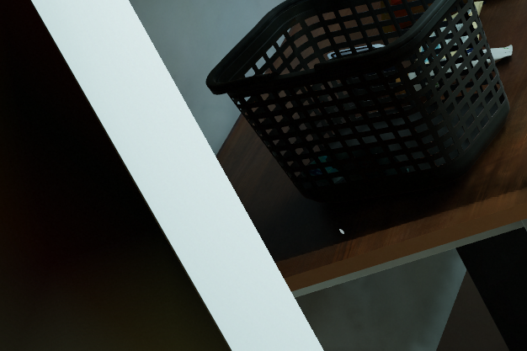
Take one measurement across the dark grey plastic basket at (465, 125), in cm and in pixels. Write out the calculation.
True size: about 41.8 cm
Edges: (245, 117), (494, 61)
Size in pixels = sqrt((494 - 245)^2 + (117 - 61)^2) = 255 px
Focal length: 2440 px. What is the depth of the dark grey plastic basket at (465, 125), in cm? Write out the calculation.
Distance = focal length * true size / size in pixels = 2440 * 41.8 / 255 = 400.0 cm
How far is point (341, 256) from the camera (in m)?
3.82
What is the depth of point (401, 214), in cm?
386.1
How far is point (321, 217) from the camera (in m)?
3.99
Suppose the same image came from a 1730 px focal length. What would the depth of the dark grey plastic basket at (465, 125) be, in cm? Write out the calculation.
Distance = focal length * true size / size in pixels = 1730 * 41.8 / 255 = 283.6 cm
